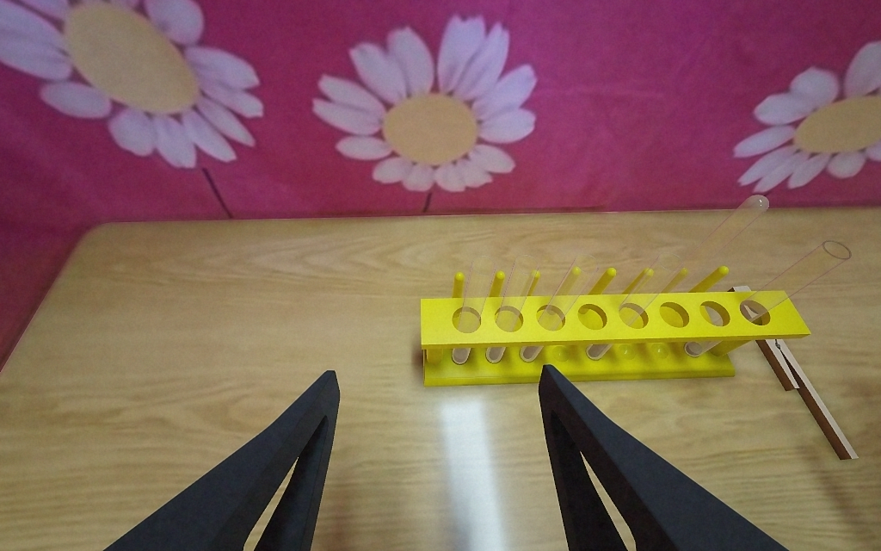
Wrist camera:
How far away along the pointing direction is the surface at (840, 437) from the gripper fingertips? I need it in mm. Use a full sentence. The along-axis distance from the fingertips to the surface at (840, 437) works out to 92 millimetres.
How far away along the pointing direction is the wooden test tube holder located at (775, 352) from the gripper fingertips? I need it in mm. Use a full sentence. The along-axis distance from the fingertips to the wooden test tube holder located at (775, 352) works out to 161 millimetres.
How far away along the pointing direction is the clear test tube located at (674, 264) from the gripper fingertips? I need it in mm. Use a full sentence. The along-axis distance from the fingertips to the clear test tube located at (674, 264) works out to 110 millimetres.
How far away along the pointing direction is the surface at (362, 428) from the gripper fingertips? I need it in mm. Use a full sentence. The along-axis distance from the fingertips to the surface at (362, 428) works out to 101 millimetres.
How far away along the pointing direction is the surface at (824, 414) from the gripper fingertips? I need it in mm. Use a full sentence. The along-axis distance from the fingertips to the surface at (824, 414) works out to 110 millimetres.
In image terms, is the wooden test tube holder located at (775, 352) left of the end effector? no
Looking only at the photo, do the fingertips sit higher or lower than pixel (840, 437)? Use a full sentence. In the photo, the fingertips appear higher than pixel (840, 437).
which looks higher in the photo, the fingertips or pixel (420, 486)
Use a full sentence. In the photo, the fingertips appear higher than pixel (420, 486).
